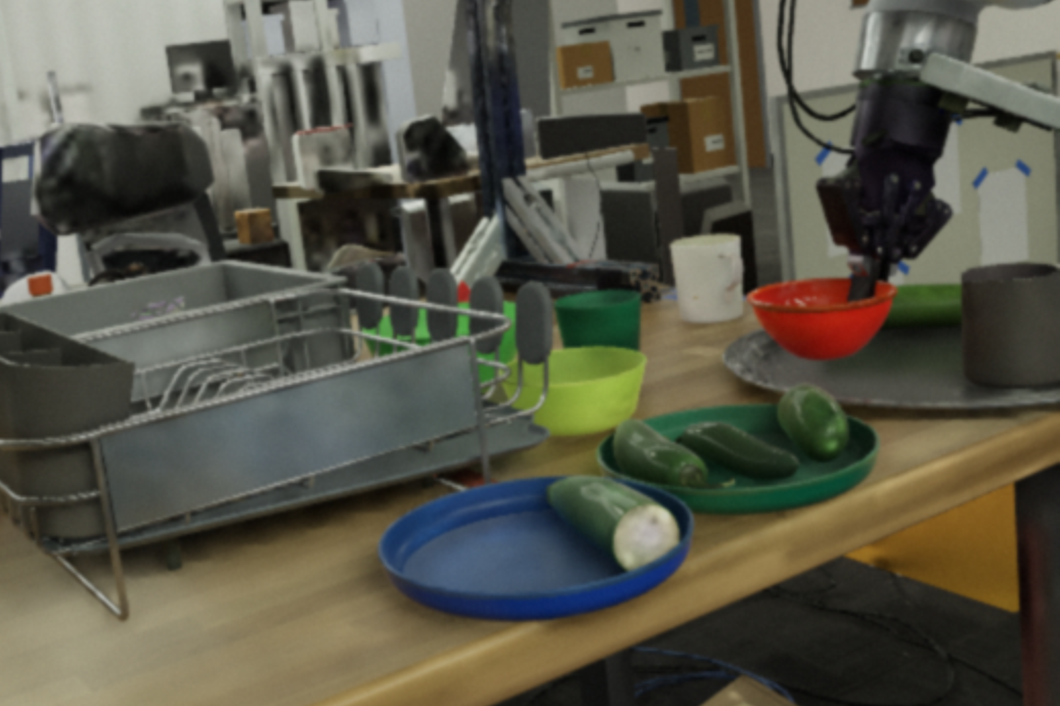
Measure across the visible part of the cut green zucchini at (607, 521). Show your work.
Real size: about 4.0 cm
Opposite edges: (591, 544), (632, 489)
Apparent size = sqrt((632 - 591)^2 + (544 - 489)^2) = 69 px
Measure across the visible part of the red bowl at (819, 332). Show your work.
Real size: about 9.5 cm
Opposite edges: (757, 319), (886, 319)
Apparent size = 886 - 757 = 129 px
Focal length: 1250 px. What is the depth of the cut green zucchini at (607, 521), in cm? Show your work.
Distance from the camera = focal length * real size / apparent size = 1250 * 4.0 / 69 = 72.5 cm
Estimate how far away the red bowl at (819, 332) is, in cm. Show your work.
Distance from the camera = focal length * real size / apparent size = 1250 * 9.5 / 129 = 92.1 cm
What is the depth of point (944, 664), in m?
2.05
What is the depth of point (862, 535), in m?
0.79
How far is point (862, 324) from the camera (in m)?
0.95
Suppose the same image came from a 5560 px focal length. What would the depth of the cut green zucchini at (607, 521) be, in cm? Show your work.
Distance from the camera = focal length * real size / apparent size = 5560 * 4.0 / 69 = 322.3 cm
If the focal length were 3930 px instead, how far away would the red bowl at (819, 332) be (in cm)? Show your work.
Distance from the camera = focal length * real size / apparent size = 3930 * 9.5 / 129 = 289.4 cm
